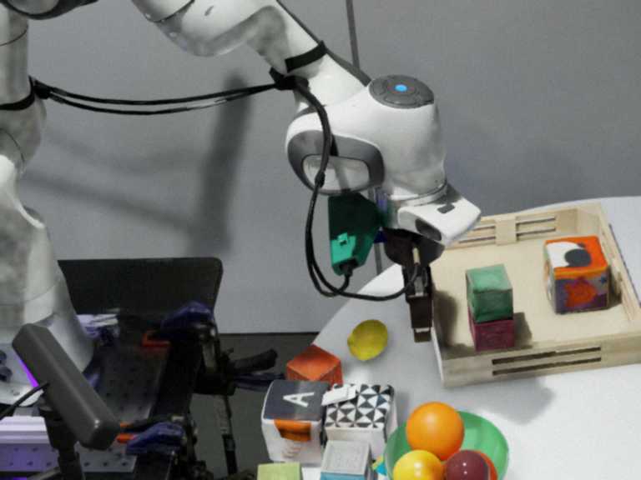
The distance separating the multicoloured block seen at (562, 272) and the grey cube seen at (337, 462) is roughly 43 cm.
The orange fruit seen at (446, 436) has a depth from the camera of 175 cm.
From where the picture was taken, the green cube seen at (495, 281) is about 195 cm away.
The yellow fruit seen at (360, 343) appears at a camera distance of 198 cm.
